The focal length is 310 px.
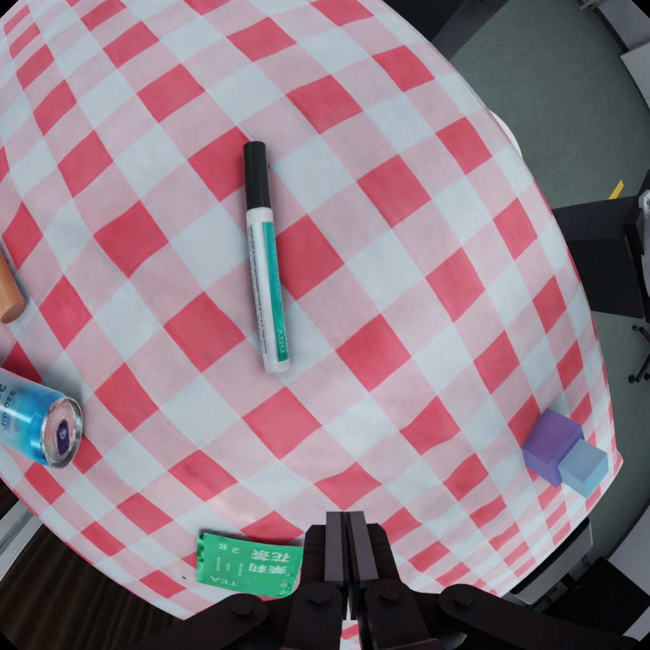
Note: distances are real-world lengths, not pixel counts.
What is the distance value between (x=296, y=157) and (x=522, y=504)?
1.394 ft

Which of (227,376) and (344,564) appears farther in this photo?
(227,376)

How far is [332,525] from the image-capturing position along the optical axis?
0.088 meters

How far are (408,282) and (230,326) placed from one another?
12.4cm

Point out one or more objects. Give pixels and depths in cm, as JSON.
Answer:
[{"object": "green flat packet", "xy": [269, 576], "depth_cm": 21.6}, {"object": "black marker cap", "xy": [263, 197], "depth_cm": 16.9}, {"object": "light blue cube", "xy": [577, 471], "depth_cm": 18.2}, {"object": "purple cube", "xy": [557, 445], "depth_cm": 21.0}, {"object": "white marker", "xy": [268, 274], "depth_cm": 17.5}]

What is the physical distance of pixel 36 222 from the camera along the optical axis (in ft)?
0.497

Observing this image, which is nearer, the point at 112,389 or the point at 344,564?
the point at 344,564

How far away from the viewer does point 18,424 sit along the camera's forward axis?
12.0 centimetres

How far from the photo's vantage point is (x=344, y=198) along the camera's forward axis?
0.193 metres

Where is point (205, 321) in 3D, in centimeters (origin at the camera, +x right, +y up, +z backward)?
(-7.6, 0.2, -18.6)

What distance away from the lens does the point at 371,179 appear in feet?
0.629

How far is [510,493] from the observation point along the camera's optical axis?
0.261 m

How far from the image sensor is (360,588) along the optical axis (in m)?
0.062

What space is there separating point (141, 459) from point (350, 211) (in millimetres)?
240

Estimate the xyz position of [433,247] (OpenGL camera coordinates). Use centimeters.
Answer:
(7.7, 5.5, -20.5)

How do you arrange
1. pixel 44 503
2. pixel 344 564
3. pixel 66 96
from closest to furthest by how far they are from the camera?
pixel 344 564 < pixel 66 96 < pixel 44 503

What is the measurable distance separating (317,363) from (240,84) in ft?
0.676

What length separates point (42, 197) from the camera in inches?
5.82
